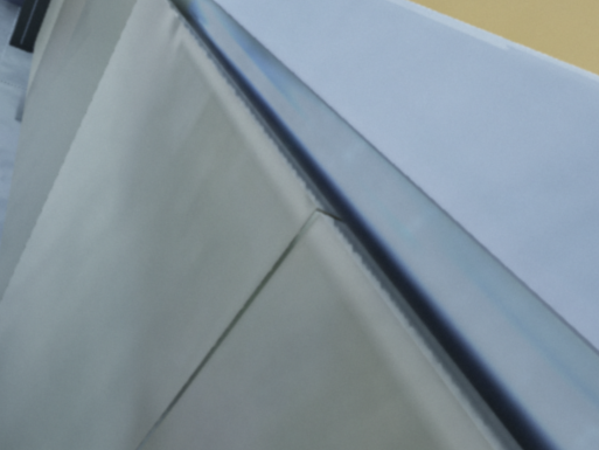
[request] what is distance of pixel (x=342, y=323) to the camera
1) 152 mm
2) 52 mm
3) 89 mm
4) 30 mm
[reply] 1)
[request] what is distance of the cabinet door near (x=182, y=182) to the camera
1) 557 mm
2) 265 mm
[reply] 2)
[request] what is distance of pixel (x=288, y=256) to the camera
1) 512 mm
2) 360 mm
3) 178 mm
4) 253 mm
[reply] 3)
[request] what is distance of pixel (x=338, y=88) to the camera
1) 254 mm
2) 422 mm
3) 153 mm
4) 92 mm
[reply] 3)
[request] what is distance of pixel (x=48, y=175) to the camera
1) 636 mm
2) 343 mm
3) 100 mm
4) 185 mm
[reply] 1)
[request] what is distance of pixel (x=377, y=221) to the camera
1) 175 mm
2) 361 mm
3) 85 mm
[reply] 1)
[request] Pixel (x=530, y=298) — depth?
1) 133 mm
2) 81 mm
[reply] 1)
